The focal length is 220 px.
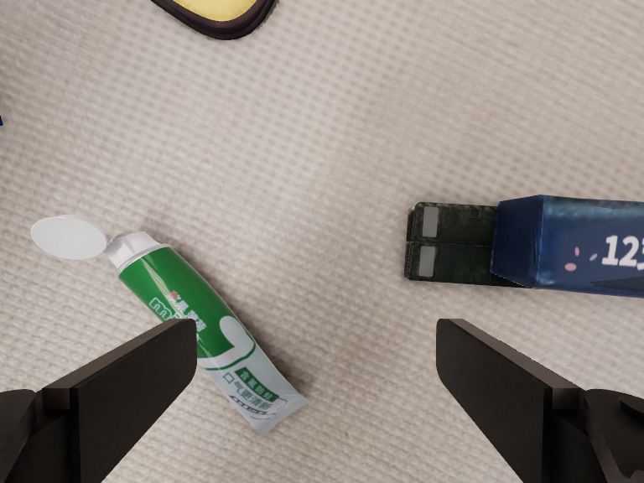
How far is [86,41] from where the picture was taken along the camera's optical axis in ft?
0.591

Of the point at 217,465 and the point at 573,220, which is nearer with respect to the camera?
the point at 573,220

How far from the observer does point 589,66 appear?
0.180 metres

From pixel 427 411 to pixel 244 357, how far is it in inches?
6.48

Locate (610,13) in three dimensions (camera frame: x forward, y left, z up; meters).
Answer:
(0.179, -0.237, 0.187)

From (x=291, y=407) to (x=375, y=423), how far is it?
77mm

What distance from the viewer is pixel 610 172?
0.183 meters

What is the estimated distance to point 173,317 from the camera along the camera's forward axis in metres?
0.149

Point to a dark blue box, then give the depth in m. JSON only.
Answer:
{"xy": [610, 231], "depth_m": 0.130}

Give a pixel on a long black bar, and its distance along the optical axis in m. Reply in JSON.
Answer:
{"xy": [445, 240], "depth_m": 0.170}

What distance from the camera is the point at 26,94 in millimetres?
181

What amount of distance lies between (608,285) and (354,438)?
0.703 ft

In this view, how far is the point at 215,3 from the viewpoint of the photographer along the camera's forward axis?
0.558 feet

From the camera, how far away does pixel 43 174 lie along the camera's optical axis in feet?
0.600

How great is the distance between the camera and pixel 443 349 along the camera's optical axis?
0.240 feet

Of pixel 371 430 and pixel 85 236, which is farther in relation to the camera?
pixel 371 430

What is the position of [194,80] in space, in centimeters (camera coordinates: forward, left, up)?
(18.2, 10.6, 13.5)

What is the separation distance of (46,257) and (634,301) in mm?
504

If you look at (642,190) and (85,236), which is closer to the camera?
(85,236)
